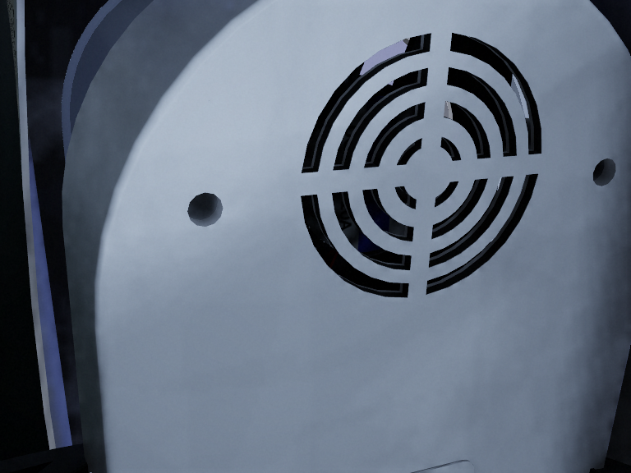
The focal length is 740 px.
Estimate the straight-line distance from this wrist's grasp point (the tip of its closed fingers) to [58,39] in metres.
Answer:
0.15

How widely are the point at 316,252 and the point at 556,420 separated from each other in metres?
0.05

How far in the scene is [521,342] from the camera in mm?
91

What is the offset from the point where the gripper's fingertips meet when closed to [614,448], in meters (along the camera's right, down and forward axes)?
(0.047, -0.002, 0.007)

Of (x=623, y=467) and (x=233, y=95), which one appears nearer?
(x=233, y=95)

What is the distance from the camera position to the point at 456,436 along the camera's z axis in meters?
0.09

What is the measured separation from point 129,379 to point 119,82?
31 mm

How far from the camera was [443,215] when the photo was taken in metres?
0.08

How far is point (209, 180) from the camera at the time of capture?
6.8 centimetres

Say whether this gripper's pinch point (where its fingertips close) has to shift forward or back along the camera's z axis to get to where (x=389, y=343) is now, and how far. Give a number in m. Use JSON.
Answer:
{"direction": "back", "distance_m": 0.036}

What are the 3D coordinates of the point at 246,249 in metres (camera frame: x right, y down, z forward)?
(-0.007, 0.001, 0.072)

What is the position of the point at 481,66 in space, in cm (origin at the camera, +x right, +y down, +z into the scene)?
(1.7, -1.7, 7.5)

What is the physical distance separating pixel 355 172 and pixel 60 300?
7.10 inches

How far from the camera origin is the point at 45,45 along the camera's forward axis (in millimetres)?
205

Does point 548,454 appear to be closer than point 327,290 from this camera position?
No

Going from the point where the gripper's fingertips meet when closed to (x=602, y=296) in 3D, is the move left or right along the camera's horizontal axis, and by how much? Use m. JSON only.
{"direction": "right", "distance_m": 0.032}

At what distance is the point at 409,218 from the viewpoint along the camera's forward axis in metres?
0.08

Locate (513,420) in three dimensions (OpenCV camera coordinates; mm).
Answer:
(26, 24, 95)

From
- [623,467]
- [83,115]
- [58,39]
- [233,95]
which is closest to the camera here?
[233,95]

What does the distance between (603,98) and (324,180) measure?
3.4 centimetres

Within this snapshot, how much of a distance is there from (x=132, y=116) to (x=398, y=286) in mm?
47

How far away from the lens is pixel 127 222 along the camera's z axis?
0.07 metres

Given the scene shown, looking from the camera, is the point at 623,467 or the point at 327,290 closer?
the point at 327,290

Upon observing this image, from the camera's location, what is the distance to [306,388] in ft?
0.27

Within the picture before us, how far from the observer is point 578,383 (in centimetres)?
9.8

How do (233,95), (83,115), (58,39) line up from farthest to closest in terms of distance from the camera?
(58,39), (83,115), (233,95)
